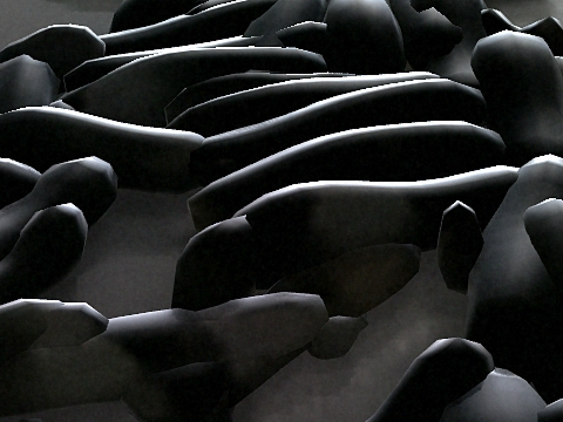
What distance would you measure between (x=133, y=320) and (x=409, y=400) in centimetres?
5.7

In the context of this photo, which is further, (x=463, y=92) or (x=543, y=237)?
(x=463, y=92)

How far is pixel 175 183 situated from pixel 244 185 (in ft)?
0.064

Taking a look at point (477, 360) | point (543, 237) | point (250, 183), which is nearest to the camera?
point (477, 360)

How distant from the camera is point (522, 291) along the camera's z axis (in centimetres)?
24.1

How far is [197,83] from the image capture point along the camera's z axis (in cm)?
31.9

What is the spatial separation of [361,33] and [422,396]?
13.5 centimetres

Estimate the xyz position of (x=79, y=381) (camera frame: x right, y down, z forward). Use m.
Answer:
(-0.034, 0.029, 0.243)

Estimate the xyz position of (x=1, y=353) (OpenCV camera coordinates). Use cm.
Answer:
(-4.7, 2.4, 24.5)

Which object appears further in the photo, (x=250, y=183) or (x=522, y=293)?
(x=250, y=183)

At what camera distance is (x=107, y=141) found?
12.04 inches

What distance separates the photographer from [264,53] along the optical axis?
1.095 ft

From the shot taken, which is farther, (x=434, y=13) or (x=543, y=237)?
(x=434, y=13)

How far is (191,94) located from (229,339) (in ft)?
0.275

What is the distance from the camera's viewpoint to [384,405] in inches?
8.87

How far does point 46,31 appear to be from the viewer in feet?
1.128

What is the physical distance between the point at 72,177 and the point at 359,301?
0.071 m

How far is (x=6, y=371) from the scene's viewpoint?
0.244m

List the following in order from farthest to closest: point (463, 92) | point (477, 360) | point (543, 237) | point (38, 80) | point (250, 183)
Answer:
point (38, 80)
point (463, 92)
point (250, 183)
point (543, 237)
point (477, 360)

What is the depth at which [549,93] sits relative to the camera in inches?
12.15

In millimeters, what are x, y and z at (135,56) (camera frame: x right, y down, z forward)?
(-34, -36, 337)

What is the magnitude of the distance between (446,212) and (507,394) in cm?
5.3

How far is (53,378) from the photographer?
0.242 metres
